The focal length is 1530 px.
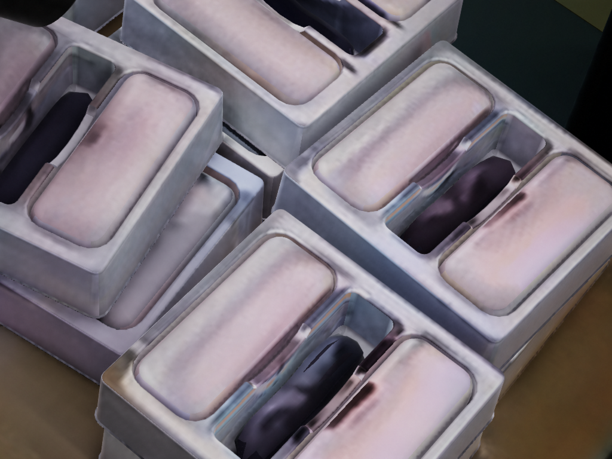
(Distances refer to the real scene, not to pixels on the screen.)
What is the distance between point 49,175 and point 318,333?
0.457ft

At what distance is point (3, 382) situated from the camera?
2.287 feet

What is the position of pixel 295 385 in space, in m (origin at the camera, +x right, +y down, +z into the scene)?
(-0.004, 0.066, 0.649)

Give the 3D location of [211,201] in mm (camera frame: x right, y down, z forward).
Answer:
(-45, -13, 724)

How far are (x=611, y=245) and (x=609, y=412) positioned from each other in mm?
79

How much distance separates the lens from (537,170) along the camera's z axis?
71.9 centimetres

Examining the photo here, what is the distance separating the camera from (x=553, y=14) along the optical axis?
1882 millimetres

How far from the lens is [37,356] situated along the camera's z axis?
2.317ft

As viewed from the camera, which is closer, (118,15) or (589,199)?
(589,199)

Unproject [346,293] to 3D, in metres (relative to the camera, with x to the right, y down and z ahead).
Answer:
(0.018, 0.028, 0.663)

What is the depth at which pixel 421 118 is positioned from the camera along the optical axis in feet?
2.350

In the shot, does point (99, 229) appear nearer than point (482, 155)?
Yes

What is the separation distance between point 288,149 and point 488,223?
0.104 metres

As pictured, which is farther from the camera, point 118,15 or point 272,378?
point 118,15

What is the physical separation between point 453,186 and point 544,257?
6.3 cm

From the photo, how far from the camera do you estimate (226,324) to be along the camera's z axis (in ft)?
2.109

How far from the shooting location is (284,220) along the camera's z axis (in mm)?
680

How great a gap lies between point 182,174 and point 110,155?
0.038m

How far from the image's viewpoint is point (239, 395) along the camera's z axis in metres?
0.629

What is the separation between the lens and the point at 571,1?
189.3 cm

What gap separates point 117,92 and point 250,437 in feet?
0.586

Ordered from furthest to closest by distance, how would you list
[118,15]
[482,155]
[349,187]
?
[118,15] > [482,155] > [349,187]

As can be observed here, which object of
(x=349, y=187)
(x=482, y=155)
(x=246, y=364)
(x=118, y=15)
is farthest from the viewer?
(x=118, y=15)
